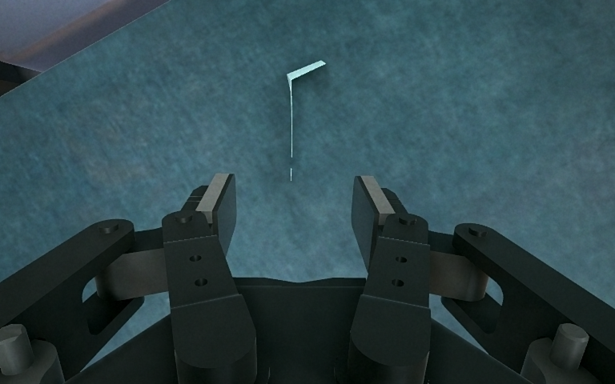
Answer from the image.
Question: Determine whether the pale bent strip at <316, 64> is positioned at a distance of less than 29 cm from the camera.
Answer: Yes

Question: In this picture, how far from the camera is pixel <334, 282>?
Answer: 8.9 cm

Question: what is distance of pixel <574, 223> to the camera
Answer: 25.1 cm

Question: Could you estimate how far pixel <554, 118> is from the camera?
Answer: 24.1 cm

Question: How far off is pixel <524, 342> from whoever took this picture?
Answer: 8.8 cm

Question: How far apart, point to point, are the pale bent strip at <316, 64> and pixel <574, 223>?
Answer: 19.1 cm

